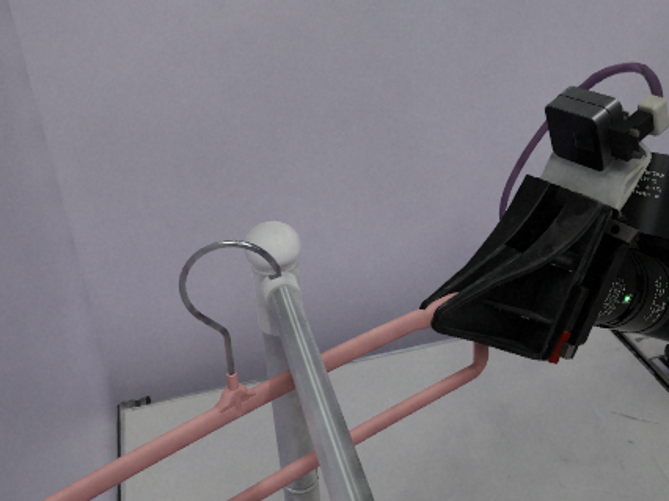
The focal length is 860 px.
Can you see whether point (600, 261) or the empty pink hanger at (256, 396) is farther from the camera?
point (600, 261)
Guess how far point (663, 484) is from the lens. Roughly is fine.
approx. 100 cm
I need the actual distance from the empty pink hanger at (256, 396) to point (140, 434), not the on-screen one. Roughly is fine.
approx. 80 cm
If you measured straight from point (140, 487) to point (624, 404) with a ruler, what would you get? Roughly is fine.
approx. 63 cm
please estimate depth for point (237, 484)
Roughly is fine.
approx. 107 cm
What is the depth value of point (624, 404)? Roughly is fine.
approx. 113 cm
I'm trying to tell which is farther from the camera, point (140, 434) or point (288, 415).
point (140, 434)
